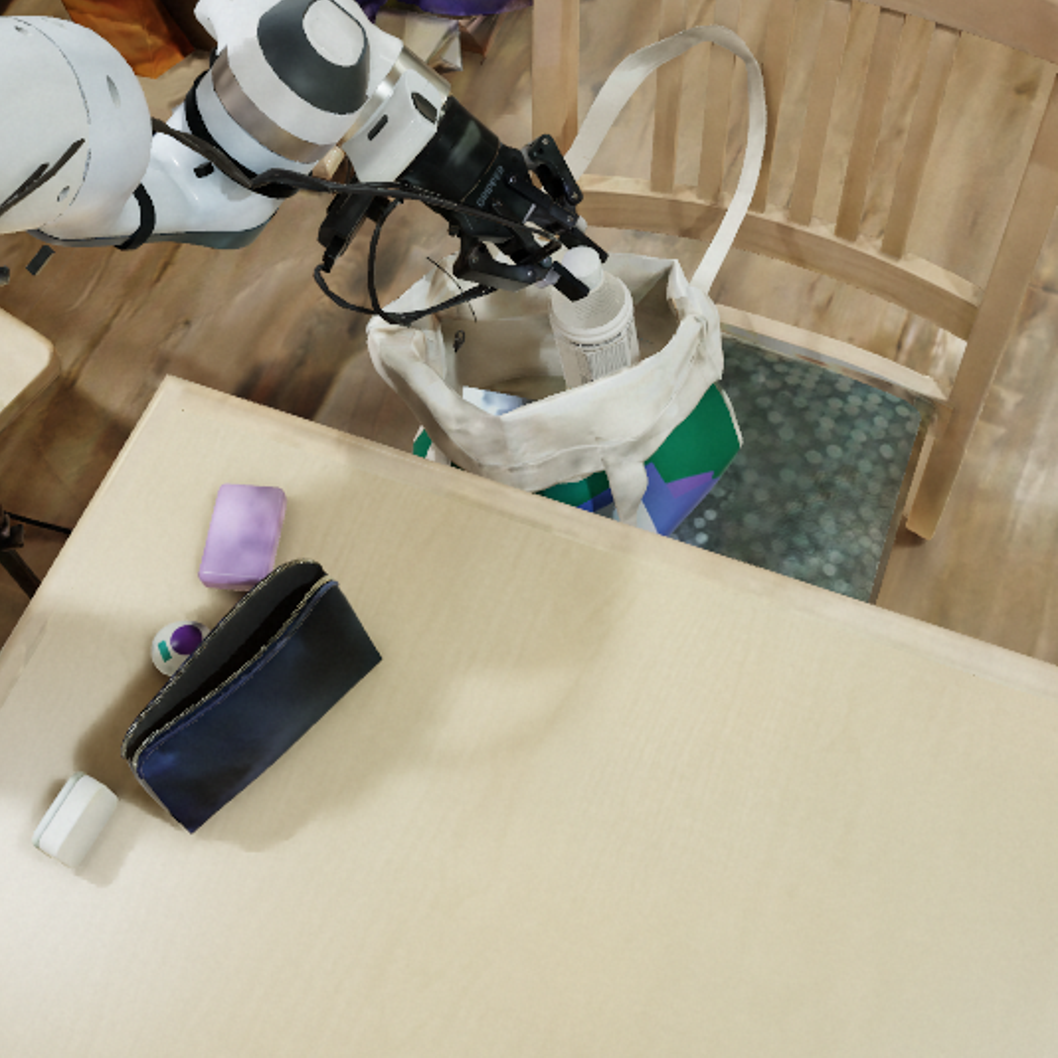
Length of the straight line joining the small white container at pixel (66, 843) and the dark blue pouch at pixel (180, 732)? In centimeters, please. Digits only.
11.8
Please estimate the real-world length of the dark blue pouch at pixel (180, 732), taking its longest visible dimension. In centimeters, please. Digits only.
17.0
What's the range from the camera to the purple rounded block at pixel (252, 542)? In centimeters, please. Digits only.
102.4
